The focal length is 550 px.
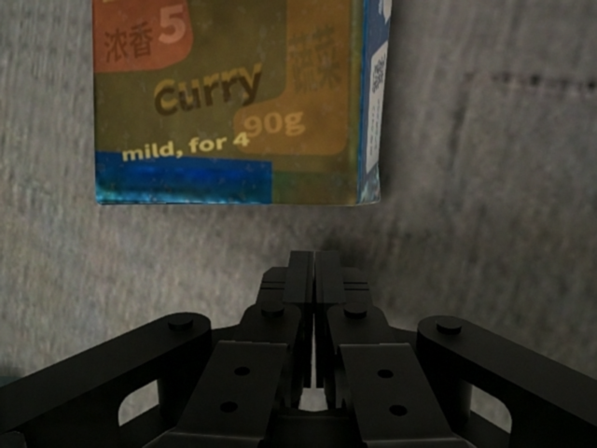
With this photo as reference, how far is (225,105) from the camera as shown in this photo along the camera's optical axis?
0.148 m

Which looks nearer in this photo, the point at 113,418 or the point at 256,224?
the point at 113,418

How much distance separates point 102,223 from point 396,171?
11.2cm

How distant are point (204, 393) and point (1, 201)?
0.183m

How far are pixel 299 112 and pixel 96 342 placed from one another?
127 millimetres

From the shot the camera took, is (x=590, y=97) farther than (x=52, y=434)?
Yes

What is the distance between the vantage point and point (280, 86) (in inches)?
5.57

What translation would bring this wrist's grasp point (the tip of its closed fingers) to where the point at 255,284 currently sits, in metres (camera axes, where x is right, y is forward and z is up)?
(-0.019, 0.026, -0.001)

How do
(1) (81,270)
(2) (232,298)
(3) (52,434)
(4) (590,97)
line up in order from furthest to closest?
(1) (81,270) → (2) (232,298) → (4) (590,97) → (3) (52,434)

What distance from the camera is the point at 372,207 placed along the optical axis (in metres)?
0.161

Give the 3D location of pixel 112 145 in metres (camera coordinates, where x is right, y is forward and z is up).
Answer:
(-0.056, 0.165, 0.024)

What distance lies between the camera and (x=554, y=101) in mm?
140

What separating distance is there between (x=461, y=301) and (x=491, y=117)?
51 millimetres

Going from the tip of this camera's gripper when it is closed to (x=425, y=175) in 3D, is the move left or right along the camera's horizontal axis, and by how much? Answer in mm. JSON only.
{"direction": "right", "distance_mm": 32}

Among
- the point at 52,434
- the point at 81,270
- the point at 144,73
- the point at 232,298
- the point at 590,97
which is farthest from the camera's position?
the point at 81,270

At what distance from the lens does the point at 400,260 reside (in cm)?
15.9

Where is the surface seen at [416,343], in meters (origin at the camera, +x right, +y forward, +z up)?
(0.024, 0.110, -0.024)

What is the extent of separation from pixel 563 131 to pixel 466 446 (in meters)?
0.101

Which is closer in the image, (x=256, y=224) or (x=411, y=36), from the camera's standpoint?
(x=411, y=36)

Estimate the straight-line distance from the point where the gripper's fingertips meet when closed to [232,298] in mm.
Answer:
40

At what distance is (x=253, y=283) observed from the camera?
0.179m

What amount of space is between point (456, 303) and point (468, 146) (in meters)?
0.044

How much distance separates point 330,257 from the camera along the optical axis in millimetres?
149

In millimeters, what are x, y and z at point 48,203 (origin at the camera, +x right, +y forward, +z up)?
(-97, 213, 8)

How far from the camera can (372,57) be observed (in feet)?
0.458

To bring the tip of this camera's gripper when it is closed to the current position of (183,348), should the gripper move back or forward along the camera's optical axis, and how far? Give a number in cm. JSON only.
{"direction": "back", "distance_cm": 5.0}

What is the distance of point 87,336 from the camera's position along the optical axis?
21.0 centimetres
